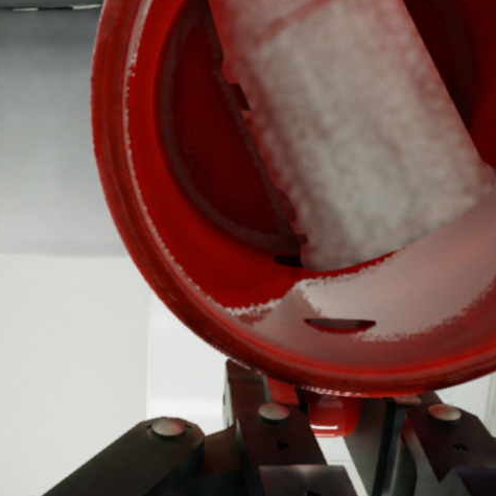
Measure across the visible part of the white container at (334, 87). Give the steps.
Actual size: about 3.8 cm
Edges: (247, 124), (426, 50)
Size in the image = sqrt((426 - 247)^2 + (124 - 50)^2) = 194 px
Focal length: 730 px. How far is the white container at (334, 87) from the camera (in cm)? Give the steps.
Depth = focal length * actual size / size in the image = 730 * 3.8 / 194 = 14.3 cm
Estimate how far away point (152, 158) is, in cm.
15.2
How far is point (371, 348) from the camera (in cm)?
12.9
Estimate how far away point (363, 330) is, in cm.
13.8
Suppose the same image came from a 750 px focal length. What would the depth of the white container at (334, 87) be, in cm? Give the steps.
Depth = focal length * actual size / size in the image = 750 * 3.8 / 194 = 14.7 cm
